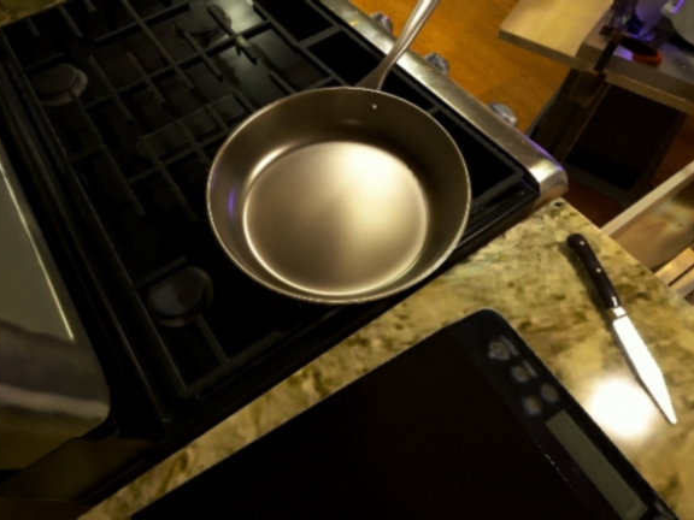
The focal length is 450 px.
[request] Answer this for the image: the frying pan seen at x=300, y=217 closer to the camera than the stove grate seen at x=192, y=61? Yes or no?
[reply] Yes
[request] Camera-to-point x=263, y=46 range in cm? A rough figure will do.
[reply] Around 73 cm
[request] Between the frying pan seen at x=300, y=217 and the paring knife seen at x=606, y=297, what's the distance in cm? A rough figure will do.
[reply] Around 32 cm
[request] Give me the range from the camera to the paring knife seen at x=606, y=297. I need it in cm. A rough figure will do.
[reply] Around 47 cm
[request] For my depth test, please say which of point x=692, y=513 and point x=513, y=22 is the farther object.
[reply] Point x=513, y=22
